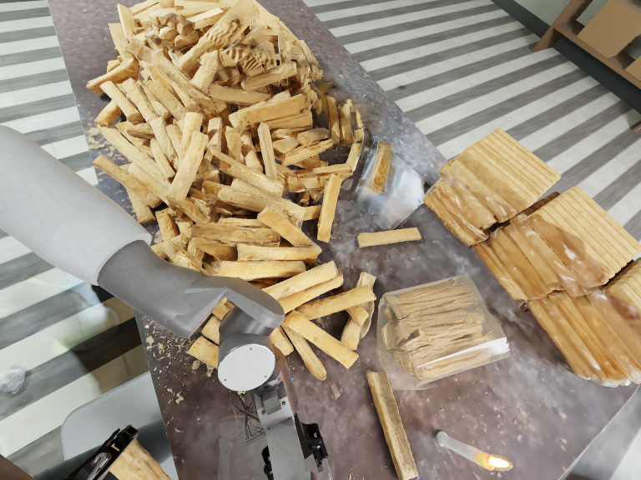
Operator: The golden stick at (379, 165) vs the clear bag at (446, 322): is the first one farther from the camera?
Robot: Yes.
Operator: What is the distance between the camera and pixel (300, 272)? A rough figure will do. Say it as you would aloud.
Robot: Fifty-five centimetres.
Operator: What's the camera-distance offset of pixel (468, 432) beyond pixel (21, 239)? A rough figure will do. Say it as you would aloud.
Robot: Twenty-eight centimetres.
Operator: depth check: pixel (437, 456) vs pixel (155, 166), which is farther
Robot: Pixel (155, 166).
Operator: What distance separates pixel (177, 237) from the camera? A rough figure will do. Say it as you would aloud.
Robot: Fifty-nine centimetres.
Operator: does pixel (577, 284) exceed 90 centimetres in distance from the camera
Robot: No.
